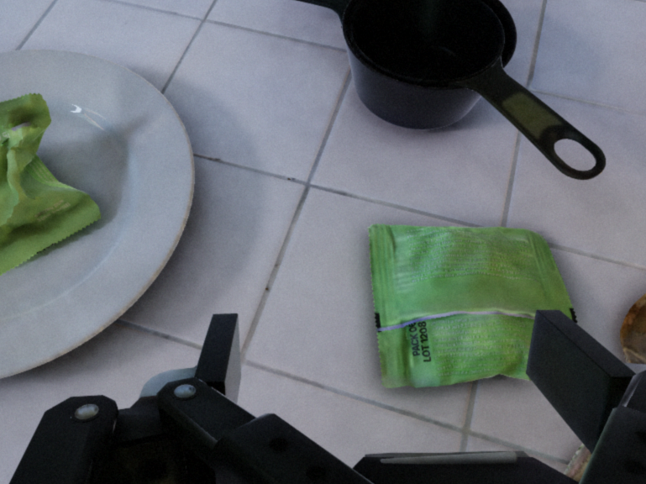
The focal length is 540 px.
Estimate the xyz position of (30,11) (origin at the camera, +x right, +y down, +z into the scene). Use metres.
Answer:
(-0.210, -0.165, 0.387)

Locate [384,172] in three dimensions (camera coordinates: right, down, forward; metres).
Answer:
(0.036, -0.041, 0.323)

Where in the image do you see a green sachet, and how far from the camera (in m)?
[468, 275], 0.265 m

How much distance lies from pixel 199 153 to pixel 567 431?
247mm

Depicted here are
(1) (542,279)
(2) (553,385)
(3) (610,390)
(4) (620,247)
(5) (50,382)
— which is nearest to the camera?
(3) (610,390)

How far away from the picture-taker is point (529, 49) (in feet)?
1.241

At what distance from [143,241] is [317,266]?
0.092 m

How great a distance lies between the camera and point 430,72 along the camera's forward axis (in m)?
0.353

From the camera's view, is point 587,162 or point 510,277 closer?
point 510,277

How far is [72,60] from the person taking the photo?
1.082 feet

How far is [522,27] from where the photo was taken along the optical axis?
1.276ft

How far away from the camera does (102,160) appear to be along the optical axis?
1.022ft

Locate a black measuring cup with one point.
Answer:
(411,100)

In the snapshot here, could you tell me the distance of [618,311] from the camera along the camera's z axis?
28.3cm

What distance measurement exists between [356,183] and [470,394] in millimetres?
133

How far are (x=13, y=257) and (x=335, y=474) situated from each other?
256mm

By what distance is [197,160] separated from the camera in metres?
0.324

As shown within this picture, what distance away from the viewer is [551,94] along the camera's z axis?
359mm

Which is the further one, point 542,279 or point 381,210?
point 381,210
